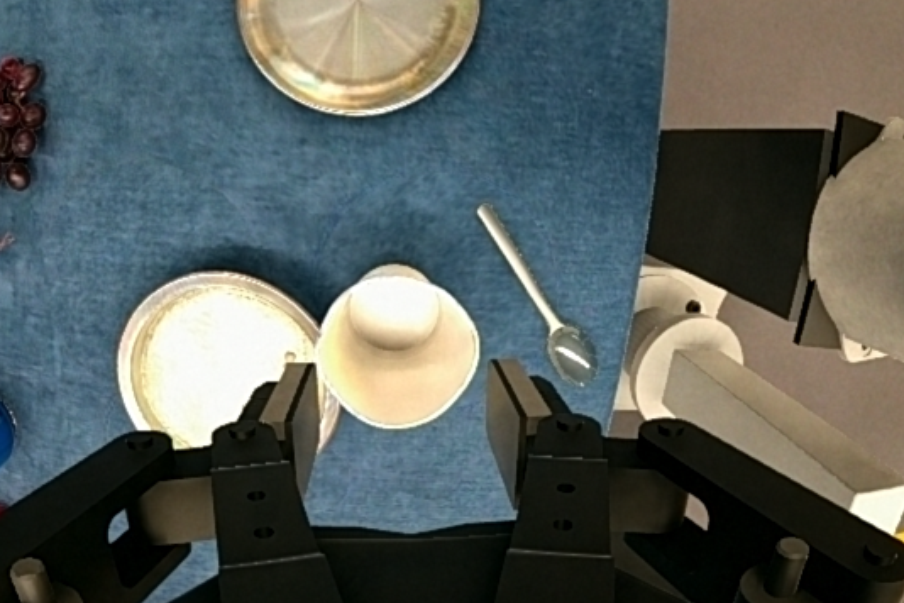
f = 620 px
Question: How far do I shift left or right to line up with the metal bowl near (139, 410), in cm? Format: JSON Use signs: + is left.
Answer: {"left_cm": 15.4}

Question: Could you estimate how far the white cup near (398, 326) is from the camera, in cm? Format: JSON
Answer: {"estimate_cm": 36.8}

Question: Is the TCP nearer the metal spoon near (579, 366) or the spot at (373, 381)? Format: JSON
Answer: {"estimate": "spot at (373, 381)"}

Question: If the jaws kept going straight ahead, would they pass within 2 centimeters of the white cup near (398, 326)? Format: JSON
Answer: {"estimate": false}

